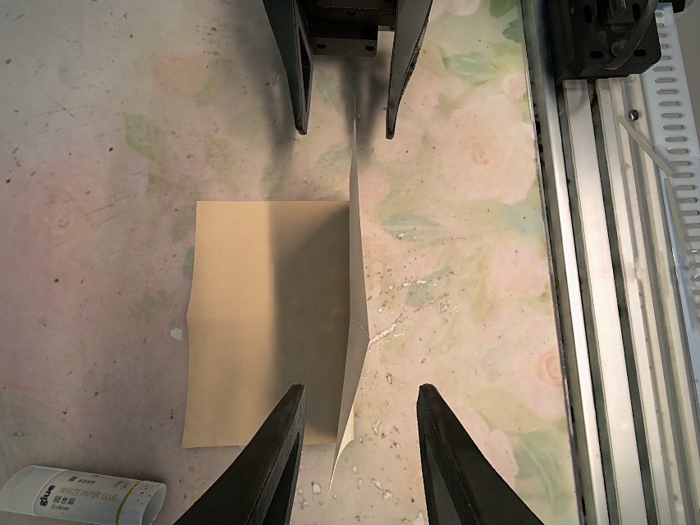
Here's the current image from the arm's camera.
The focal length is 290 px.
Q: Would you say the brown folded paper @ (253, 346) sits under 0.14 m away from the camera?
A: no
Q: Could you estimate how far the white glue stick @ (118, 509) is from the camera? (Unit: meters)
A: 0.199 m
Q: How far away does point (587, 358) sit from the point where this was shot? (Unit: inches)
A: 8.6 in
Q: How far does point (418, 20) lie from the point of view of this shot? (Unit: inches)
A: 6.6 in
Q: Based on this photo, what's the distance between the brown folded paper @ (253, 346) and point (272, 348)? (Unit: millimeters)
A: 15 mm
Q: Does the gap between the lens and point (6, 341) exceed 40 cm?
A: no
